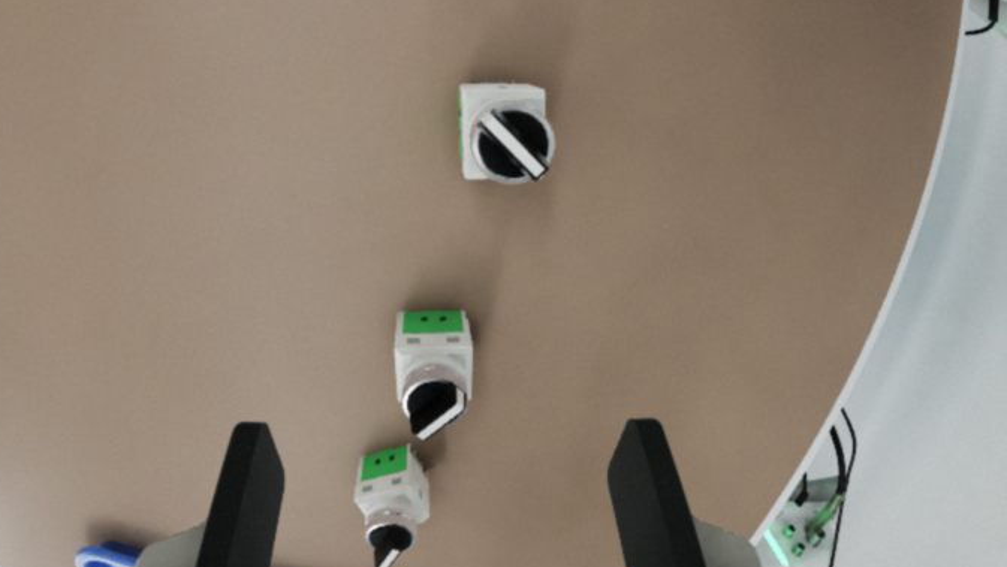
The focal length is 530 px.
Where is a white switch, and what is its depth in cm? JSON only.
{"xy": [442, 398], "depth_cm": 21.5}
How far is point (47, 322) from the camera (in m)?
0.26
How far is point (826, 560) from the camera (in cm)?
51.4
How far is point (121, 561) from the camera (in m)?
0.35
